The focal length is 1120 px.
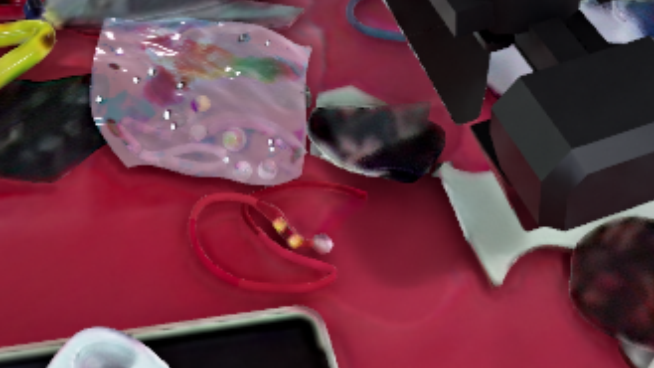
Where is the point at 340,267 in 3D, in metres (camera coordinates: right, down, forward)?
(0.006, 0.033, 0.449)

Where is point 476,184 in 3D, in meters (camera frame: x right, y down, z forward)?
(0.063, 0.000, 0.476)

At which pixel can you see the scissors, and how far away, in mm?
(163, 4), 560 mm

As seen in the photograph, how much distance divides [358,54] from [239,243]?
5.57 inches

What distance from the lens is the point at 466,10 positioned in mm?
348

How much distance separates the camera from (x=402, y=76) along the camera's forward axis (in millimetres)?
543

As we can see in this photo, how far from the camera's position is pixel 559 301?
0.442m

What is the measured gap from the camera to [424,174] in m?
0.478

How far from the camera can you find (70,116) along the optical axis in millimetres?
504

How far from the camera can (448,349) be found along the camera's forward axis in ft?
1.382

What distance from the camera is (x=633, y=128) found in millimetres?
312

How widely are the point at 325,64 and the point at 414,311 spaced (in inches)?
6.25

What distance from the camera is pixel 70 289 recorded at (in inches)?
16.99

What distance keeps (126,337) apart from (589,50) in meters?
0.178
